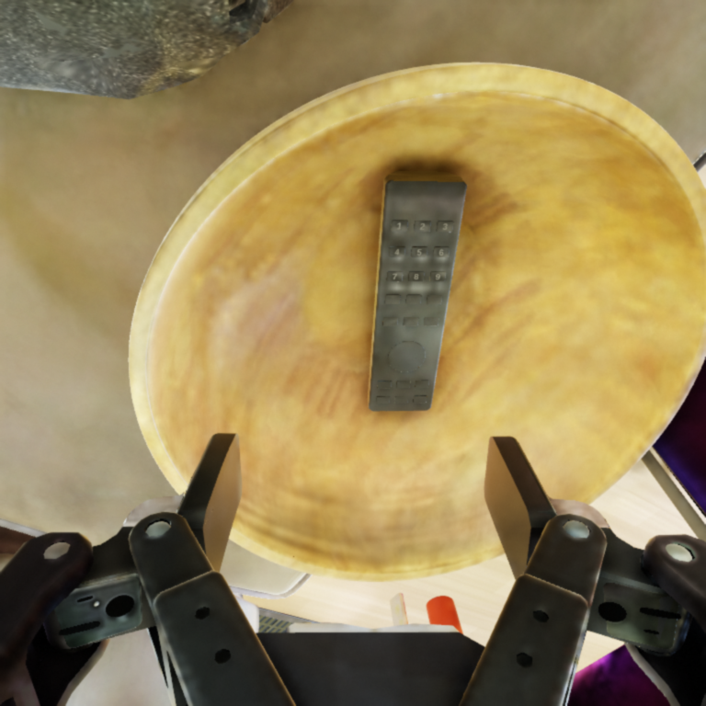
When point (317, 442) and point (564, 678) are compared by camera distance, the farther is point (317, 442).
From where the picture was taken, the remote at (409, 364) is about 34 centimeters away.
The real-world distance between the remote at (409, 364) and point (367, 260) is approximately 7 centimeters.
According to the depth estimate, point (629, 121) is 20 centimeters from the camera.
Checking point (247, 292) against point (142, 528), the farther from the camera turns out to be point (247, 292).
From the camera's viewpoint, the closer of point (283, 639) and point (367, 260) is point (283, 639).
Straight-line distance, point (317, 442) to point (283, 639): 27 centimeters.
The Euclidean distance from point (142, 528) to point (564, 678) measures 8 centimeters.
